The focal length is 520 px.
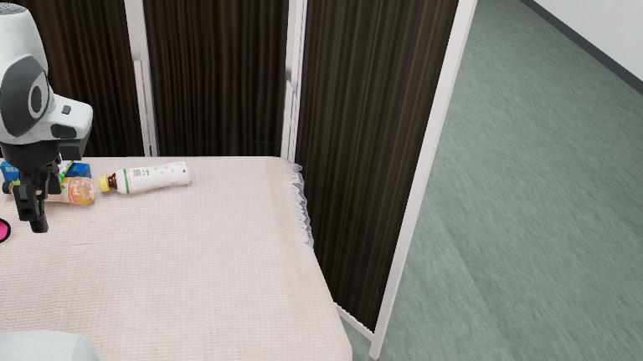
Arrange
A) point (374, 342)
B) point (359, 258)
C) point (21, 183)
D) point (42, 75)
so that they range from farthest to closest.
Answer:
point (374, 342), point (359, 258), point (21, 183), point (42, 75)

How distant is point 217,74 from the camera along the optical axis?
1614mm

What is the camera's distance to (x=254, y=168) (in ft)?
4.879

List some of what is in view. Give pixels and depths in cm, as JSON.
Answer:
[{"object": "white bottle", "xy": [139, 183], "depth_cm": 132.5}]

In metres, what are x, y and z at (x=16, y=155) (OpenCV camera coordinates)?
(-0.425, -0.034, 0.722)

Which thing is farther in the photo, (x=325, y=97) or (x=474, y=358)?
(x=474, y=358)

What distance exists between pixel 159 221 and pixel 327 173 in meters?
0.553

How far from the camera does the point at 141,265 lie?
1.164 meters

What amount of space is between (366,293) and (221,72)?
2.818 feet

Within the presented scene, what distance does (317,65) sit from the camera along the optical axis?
1.460 m

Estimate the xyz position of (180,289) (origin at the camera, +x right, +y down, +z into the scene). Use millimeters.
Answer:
(-306, 237, 1124)

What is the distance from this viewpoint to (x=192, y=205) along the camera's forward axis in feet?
4.378

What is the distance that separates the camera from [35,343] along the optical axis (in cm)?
55.4

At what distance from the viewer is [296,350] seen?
3.415 ft

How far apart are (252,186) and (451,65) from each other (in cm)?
61.3

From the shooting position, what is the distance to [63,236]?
47.41 inches

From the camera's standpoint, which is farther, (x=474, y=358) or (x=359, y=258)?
(x=474, y=358)

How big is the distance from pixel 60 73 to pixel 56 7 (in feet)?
0.682
